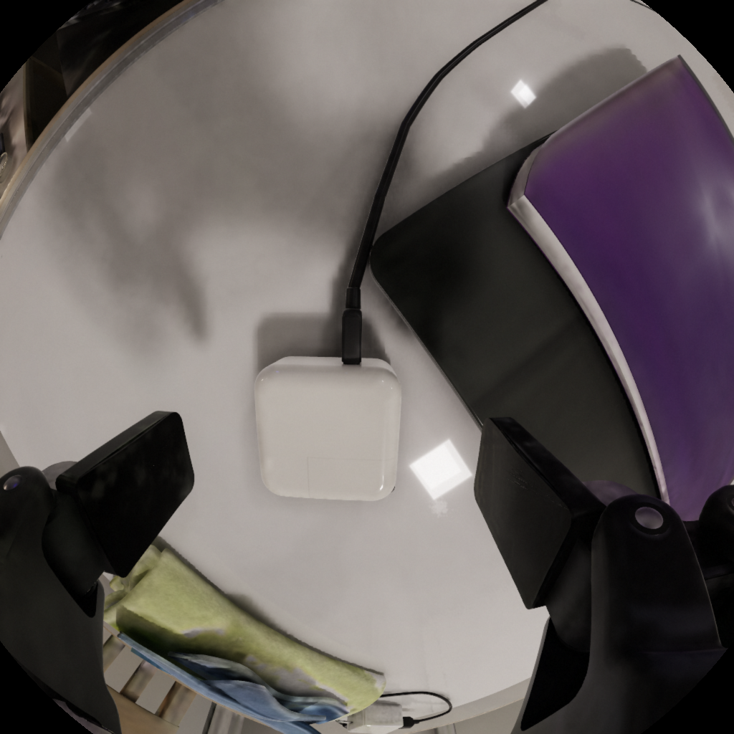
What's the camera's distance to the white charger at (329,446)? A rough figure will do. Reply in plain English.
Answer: It's roughly 4 inches from the lens.
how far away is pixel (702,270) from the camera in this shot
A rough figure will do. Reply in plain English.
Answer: It's about 3 inches away.
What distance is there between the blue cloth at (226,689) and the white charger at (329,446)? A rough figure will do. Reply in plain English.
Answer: Approximately 7 inches.
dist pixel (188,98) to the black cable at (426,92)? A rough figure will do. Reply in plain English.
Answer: Approximately 4 inches.
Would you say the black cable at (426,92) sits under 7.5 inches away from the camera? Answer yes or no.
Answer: Yes.
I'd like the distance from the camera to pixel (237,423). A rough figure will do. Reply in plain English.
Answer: 5 inches from the camera.
